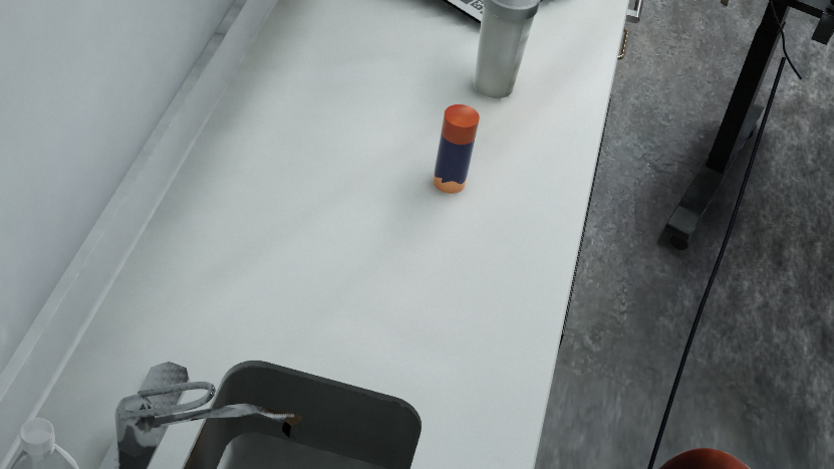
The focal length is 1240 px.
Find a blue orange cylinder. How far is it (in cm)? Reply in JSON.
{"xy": [451, 176], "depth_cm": 186.5}
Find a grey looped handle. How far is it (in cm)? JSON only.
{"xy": [172, 410], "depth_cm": 140.3}
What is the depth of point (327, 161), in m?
1.913
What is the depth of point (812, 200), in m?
3.336
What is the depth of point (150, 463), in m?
1.484
